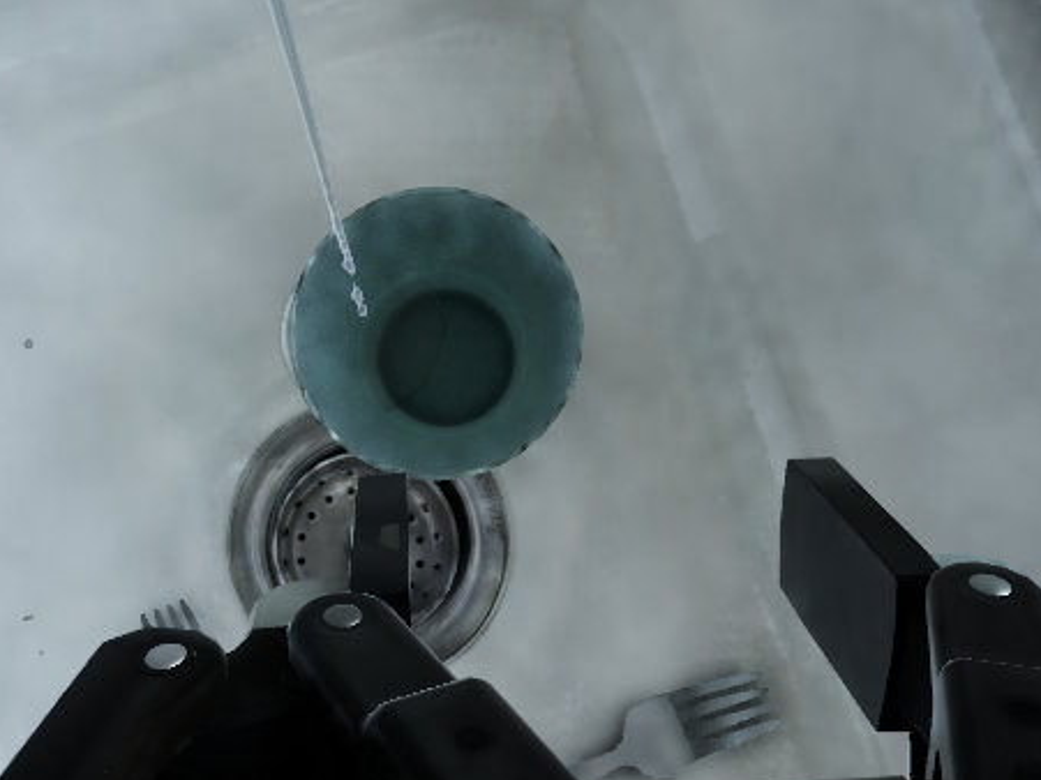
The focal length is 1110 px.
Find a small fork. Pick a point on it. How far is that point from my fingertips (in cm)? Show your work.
Where the fingertips would meet: pixel (585, 515), depth ≈ 17.0 cm
Small fork: pixel (665, 755), depth ≈ 42.7 cm
Ahead = object depth - fingertip depth = 42.7 - 17.0 = 25.7 cm
Right of the fingertips ≈ 7.0 cm
Down from the fingertips ≈ 13.1 cm
Distance = sqrt(ahead^2 + right^2 + down^2) = sqrt(25.7^2 + 7.0^2 + 13.1^2) = 29.7 cm
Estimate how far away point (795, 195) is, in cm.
39.0
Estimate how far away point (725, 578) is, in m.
0.442
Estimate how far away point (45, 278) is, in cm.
46.0
